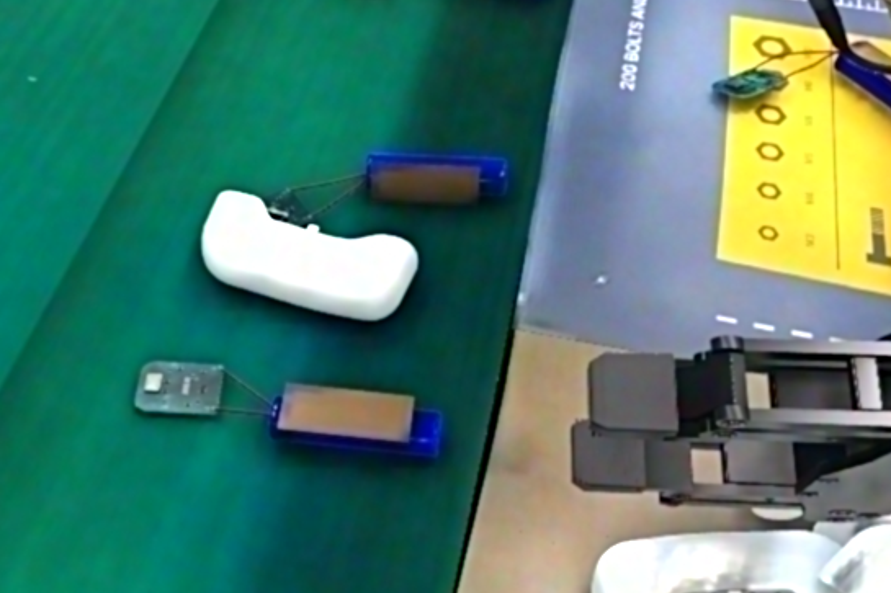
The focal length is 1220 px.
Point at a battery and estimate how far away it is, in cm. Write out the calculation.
Position in the image: (360, 409)
Edge pixels: (137, 384), (439, 434)
Apparent size = sqrt((439 - 137)^2 + (434 - 384)^2) = 306 px
Real size: about 12.7 cm
Depth = focal length * real size / apparent size = 1220 * 12.7 / 306 = 50.6 cm
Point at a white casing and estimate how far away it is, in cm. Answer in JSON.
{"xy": [705, 566], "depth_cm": 42.0}
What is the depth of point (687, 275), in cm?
55.1
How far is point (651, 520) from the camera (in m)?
0.464
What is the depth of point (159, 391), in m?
0.506
